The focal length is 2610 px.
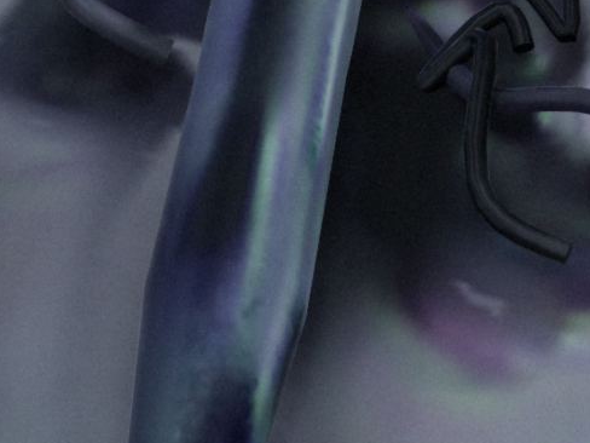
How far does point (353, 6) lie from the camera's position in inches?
24.21

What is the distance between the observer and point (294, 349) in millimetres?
546

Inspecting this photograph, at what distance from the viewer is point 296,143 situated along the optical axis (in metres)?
0.57

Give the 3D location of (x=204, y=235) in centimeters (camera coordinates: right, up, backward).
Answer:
(-1.9, -0.3, -54.6)

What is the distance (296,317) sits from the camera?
0.55 metres

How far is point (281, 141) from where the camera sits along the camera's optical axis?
0.57 m

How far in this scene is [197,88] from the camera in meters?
0.59

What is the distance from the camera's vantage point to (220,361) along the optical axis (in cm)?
52.5

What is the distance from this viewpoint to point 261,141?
0.57 meters

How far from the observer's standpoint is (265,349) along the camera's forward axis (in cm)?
53.3

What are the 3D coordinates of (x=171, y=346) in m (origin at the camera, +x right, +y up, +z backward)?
(-0.025, -0.025, -0.529)

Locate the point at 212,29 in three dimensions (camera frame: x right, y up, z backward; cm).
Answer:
(-1.9, 4.4, -60.2)
